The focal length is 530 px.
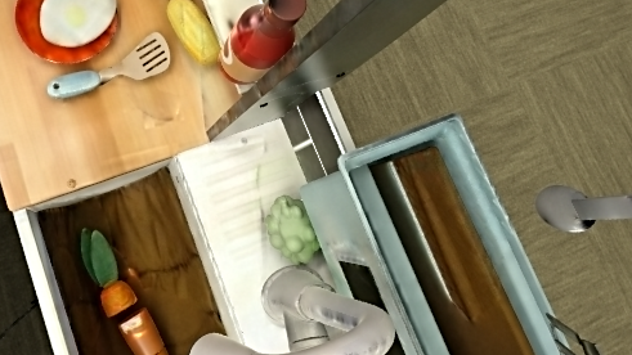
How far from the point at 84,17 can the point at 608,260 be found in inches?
49.40

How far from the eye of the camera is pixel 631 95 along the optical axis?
145.3 cm

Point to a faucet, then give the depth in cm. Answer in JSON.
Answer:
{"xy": [345, 353], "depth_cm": 30.1}

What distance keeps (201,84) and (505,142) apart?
3.135 feet

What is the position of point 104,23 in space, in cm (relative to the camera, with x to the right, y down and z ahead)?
(-19.9, -14.5, 46.0)

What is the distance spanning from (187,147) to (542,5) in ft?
3.890

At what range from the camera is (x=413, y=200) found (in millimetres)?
452

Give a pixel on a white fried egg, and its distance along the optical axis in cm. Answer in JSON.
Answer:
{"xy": [76, 19], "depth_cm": 45.2}

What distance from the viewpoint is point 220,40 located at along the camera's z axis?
1.228ft

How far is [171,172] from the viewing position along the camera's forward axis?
544 millimetres

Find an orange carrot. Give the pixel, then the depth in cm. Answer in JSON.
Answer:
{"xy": [94, 263], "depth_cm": 53.9}

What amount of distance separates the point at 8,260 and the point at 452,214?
82.0 centimetres

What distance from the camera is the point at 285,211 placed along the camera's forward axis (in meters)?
0.475

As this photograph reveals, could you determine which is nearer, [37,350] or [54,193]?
[54,193]

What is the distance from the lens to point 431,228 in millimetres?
447

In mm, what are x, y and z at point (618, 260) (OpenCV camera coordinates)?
(616, 162, 1370)

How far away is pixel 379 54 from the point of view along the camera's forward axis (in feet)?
4.036

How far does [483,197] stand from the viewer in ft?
1.352

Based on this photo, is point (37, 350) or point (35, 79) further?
point (37, 350)
